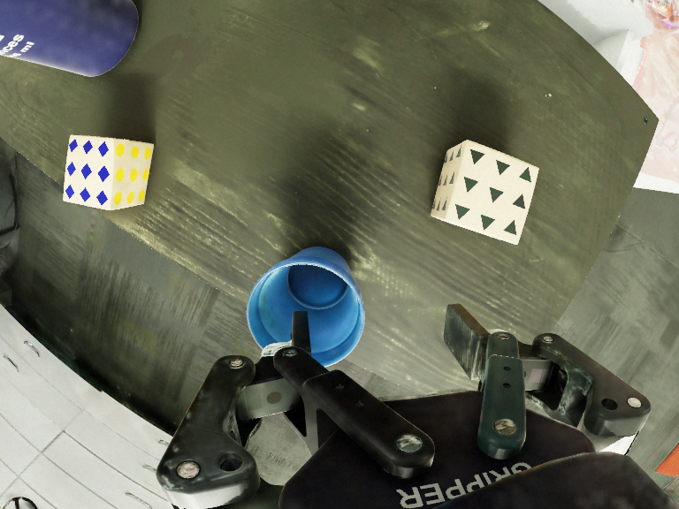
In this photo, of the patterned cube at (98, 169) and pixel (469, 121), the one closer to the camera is the patterned cube at (98, 169).
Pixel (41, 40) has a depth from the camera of 148 mm.
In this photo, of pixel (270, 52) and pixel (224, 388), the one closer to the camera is pixel (224, 388).
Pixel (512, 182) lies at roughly 208 mm from the camera.
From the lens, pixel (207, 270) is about 293 mm away.
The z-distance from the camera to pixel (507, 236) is 215 mm.
